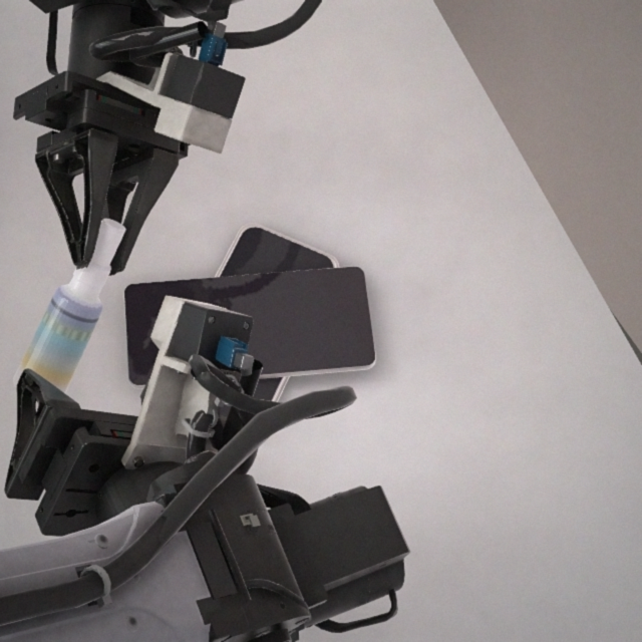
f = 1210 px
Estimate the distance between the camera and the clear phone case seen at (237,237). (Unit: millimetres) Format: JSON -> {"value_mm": 855}
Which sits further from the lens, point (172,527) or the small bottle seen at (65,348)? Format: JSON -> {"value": "small bottle seen at (65,348)"}
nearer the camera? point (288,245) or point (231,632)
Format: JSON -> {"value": "point (231,632)"}
